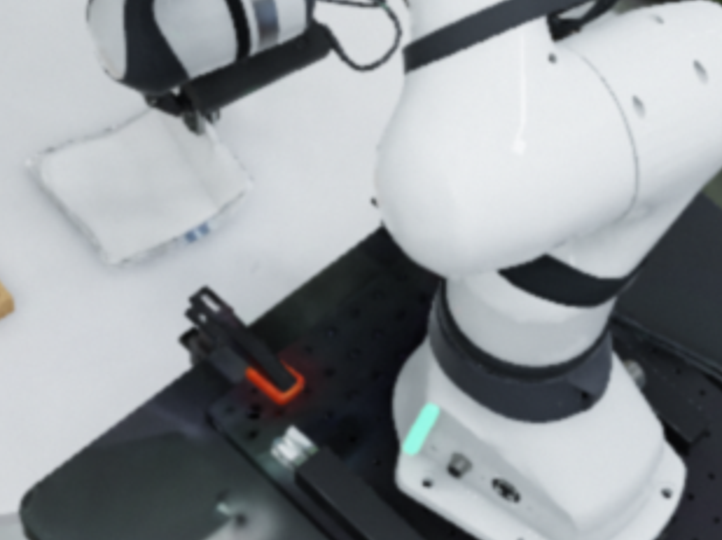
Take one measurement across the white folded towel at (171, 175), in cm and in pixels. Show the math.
Physical size ≈ 16.5 cm
Endpoints: (68, 217), (231, 151)
Apparent size = √((231 - 68)² + (217 - 151)²) = 176 px
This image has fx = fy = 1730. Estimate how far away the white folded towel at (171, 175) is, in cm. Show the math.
Distance = focal length × physical size / apparent size = 1730 × 16.5 / 176 = 162.2 cm
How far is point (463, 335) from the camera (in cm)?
111.8
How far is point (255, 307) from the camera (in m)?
1.632
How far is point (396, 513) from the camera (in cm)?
122.8
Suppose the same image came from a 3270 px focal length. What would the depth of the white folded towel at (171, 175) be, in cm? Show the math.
Distance = focal length × physical size / apparent size = 3270 × 16.5 / 176 = 306.6 cm
